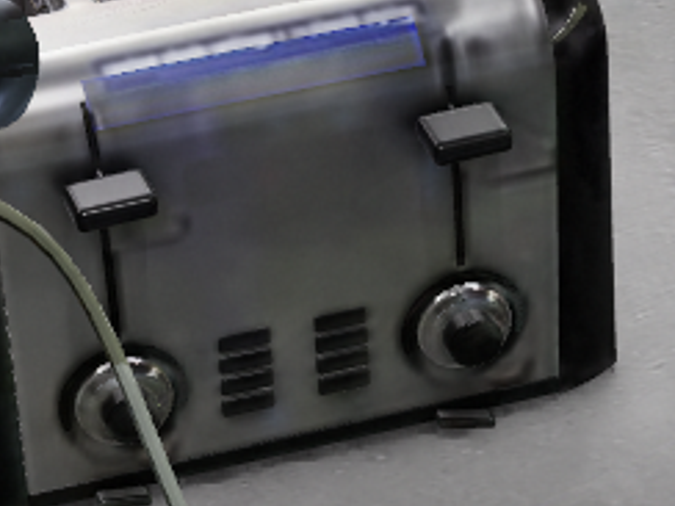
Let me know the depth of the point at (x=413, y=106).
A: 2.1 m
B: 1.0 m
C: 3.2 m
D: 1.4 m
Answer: D: 1.4 m
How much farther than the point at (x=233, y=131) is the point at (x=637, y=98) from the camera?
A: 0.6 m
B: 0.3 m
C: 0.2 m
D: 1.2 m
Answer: B: 0.3 m
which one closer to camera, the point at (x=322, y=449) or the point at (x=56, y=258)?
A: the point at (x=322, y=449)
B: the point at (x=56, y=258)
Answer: B: the point at (x=56, y=258)
